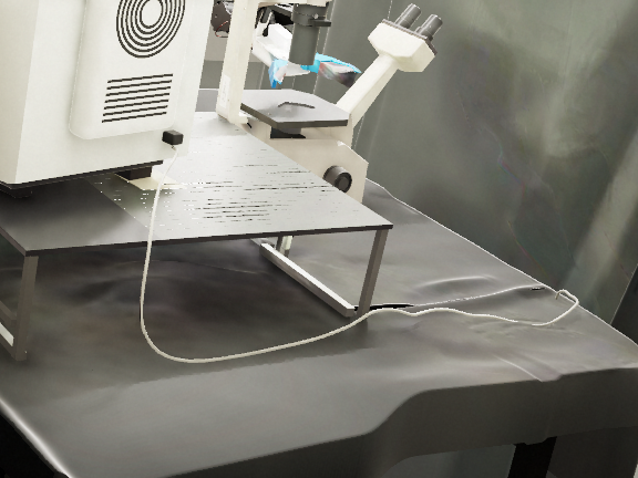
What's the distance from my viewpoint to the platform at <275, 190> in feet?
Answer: 7.8
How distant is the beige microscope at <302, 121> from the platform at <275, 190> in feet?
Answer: 1.0
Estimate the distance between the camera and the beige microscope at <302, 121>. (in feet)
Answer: 8.7
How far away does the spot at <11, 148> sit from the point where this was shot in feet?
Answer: 6.7
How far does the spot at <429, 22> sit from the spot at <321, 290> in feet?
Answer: 2.1
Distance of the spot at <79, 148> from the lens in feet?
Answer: 6.9
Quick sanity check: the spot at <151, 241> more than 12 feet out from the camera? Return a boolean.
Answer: False
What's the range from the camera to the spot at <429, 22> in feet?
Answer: 9.3
